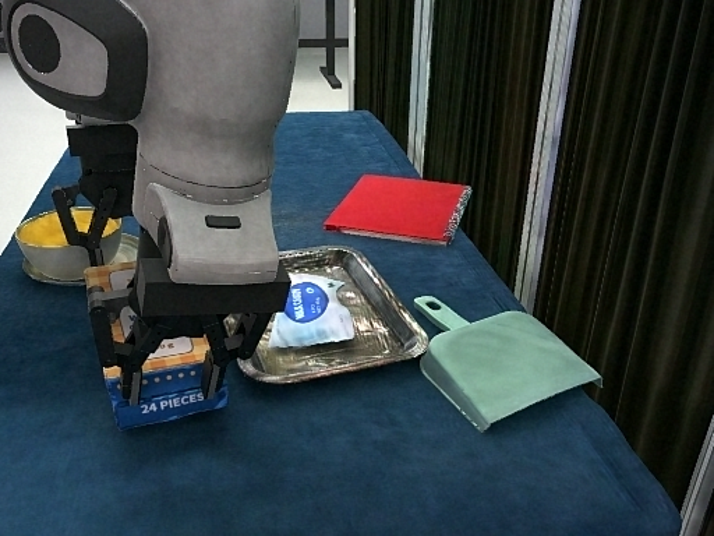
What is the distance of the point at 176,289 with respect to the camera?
0.403 meters

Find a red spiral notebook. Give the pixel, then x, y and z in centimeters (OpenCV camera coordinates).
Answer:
(396, 212), at (5.8, -8.0, 98.1)

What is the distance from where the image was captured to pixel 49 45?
15.17 inches

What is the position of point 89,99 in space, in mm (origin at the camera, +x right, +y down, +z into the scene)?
(-154, -97, 390)

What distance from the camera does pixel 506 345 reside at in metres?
0.653

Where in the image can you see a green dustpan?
(513, 365)

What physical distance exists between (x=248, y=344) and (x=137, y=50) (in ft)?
0.807

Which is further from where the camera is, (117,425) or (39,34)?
(117,425)

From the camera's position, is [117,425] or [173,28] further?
[117,425]

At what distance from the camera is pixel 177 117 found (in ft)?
1.281

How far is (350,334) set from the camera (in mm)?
677

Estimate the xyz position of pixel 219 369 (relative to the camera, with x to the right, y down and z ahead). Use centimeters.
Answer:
(-11.2, 8.2, 55.0)

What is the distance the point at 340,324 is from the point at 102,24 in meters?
0.393

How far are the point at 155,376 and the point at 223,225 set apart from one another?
204mm

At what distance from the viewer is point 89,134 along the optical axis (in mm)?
606

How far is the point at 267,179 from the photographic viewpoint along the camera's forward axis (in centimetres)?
43.8

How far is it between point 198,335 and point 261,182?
14.9 centimetres

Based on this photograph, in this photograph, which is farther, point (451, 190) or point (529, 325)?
point (451, 190)

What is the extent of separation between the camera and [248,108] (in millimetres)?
389
